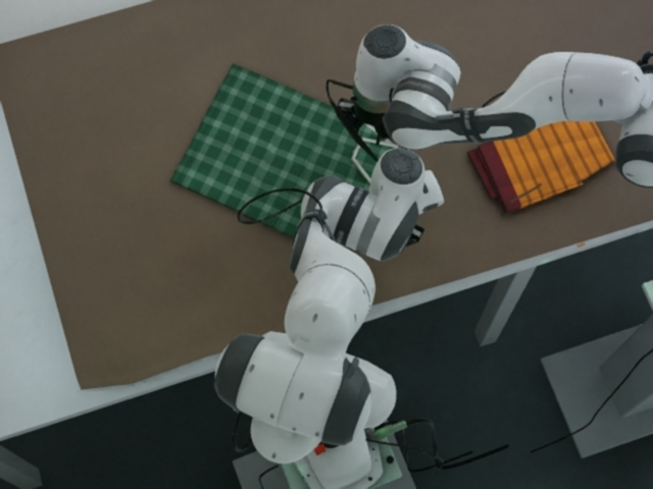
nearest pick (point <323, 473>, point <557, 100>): Point <557, 100>
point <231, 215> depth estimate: 2.2 meters
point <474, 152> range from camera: 2.2 meters
